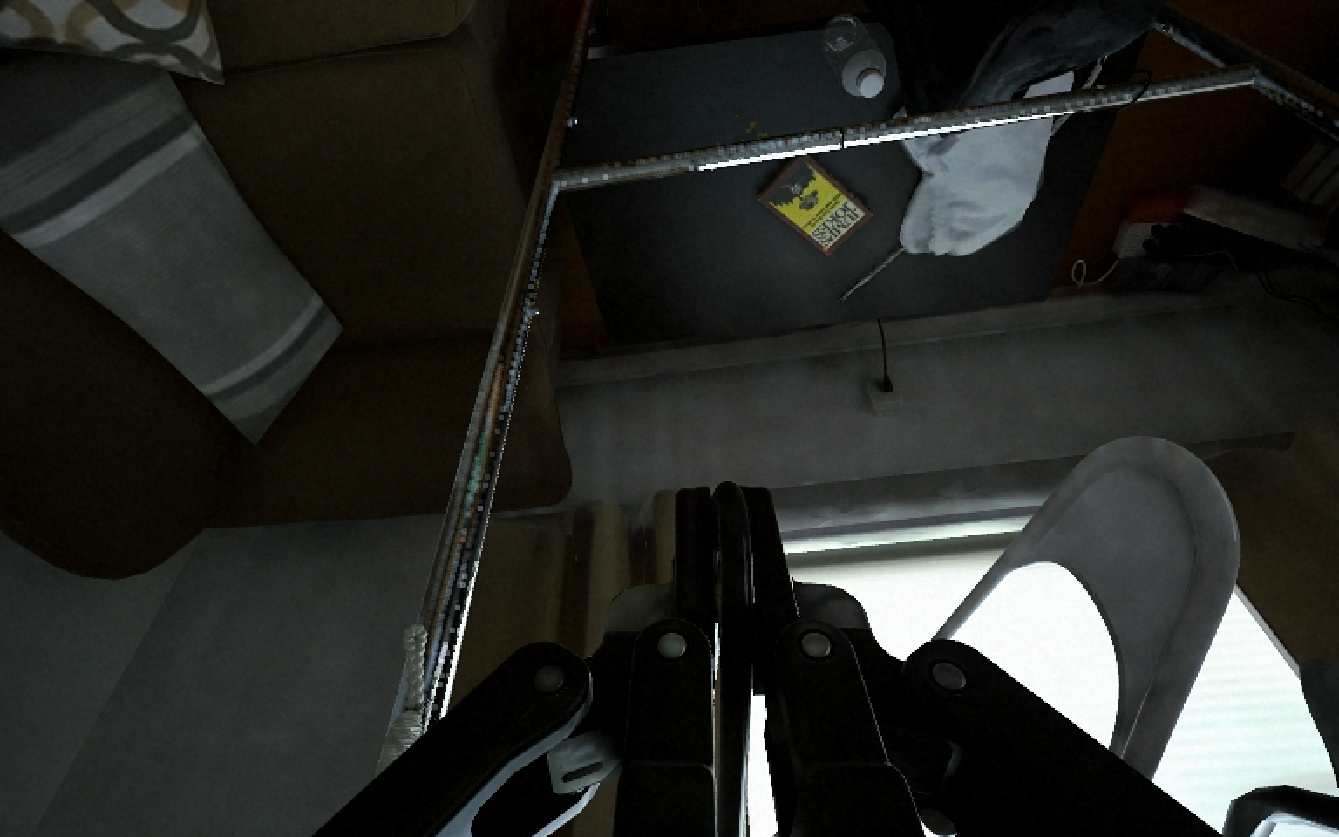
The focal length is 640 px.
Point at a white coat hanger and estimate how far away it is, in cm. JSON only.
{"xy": [1132, 496], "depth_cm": 13.8}
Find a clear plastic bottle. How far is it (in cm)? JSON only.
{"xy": [844, 49], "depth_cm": 84.5}
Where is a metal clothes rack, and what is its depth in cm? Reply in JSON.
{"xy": [450, 607], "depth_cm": 33.9}
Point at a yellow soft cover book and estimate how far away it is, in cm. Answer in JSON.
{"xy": [811, 189], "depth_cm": 110.2}
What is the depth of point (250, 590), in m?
1.56
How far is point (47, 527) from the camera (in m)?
1.08
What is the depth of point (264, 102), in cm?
99.0
